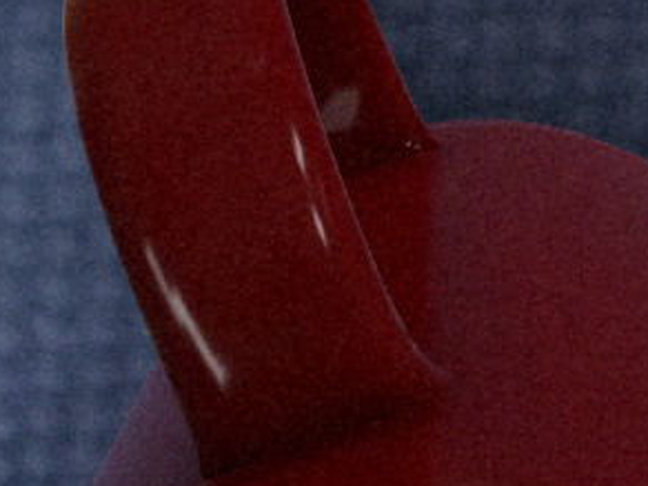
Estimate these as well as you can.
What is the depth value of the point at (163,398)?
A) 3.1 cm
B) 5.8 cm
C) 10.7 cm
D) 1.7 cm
C
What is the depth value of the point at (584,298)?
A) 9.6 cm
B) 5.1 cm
A
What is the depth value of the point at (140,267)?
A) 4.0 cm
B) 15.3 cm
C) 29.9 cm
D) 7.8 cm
D
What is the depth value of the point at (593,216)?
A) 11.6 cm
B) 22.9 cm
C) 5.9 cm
A
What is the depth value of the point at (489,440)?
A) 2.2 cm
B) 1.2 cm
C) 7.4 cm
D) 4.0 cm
C
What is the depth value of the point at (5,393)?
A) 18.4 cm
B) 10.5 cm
A
